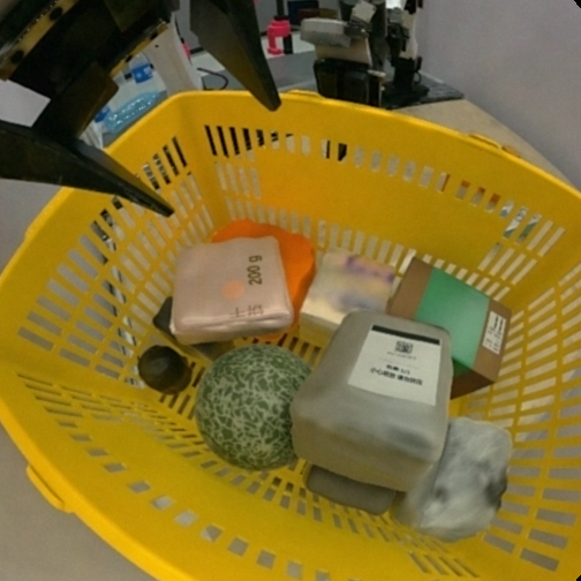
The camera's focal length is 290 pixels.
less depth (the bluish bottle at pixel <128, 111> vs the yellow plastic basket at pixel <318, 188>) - The yellow plastic basket
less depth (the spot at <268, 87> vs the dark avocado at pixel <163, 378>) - The spot at <268, 87>
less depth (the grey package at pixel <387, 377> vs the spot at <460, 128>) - The grey package at pixel <387, 377>
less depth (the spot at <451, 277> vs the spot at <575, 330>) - The spot at <575, 330>
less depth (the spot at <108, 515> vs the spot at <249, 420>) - The spot at <108, 515>
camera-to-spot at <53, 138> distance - 3.3 in
